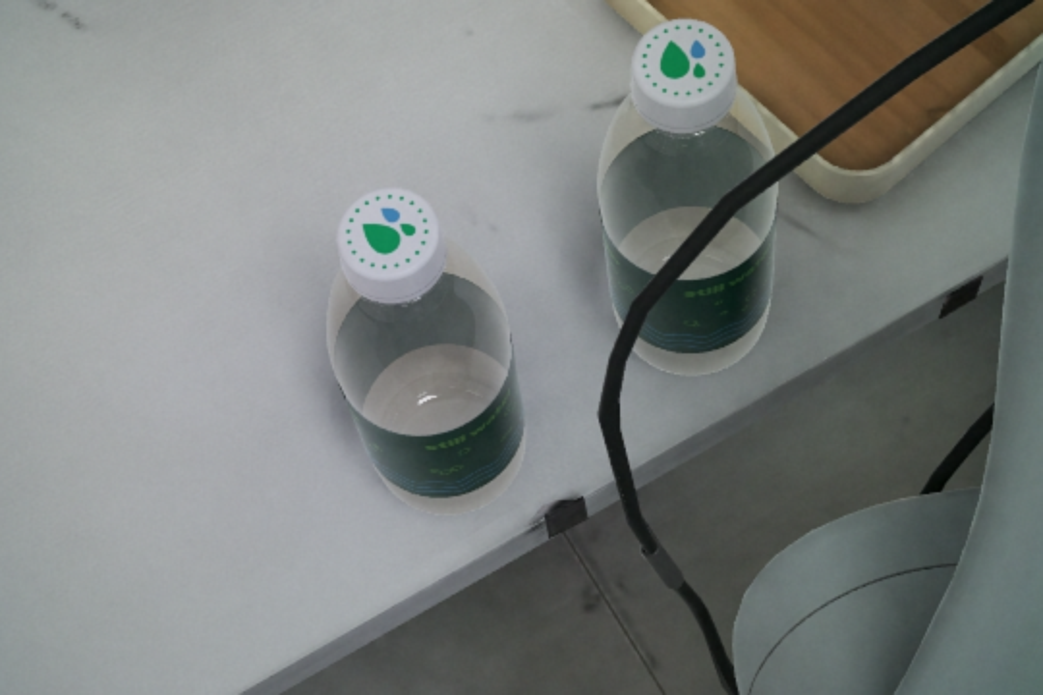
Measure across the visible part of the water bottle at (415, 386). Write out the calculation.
Real span: about 5.9 cm
Opposite edges: (348, 406), (515, 357)
Span in the image = sqrt((515 - 348)^2 + (406 - 357)^2) = 174 px
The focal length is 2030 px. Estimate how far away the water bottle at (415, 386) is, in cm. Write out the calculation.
Depth = focal length * real span / span in the image = 2030 * 5.9 / 174 = 68.8 cm
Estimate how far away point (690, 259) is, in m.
0.454
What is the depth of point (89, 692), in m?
0.756
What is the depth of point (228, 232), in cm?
82.5
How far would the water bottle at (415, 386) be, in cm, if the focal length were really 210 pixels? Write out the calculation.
Depth = focal length * real span / span in the image = 210 * 5.9 / 174 = 7.1 cm
